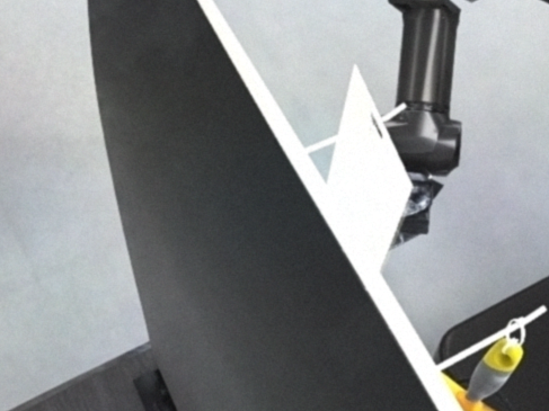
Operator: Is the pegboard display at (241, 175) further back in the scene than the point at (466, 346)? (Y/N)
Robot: N
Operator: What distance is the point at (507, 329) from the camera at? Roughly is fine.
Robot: 0.7m
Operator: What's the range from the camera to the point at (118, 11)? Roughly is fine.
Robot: 0.8m
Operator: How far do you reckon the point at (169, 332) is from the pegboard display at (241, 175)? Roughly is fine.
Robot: 0.6m
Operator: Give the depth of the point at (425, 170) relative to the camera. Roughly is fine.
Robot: 1.4m
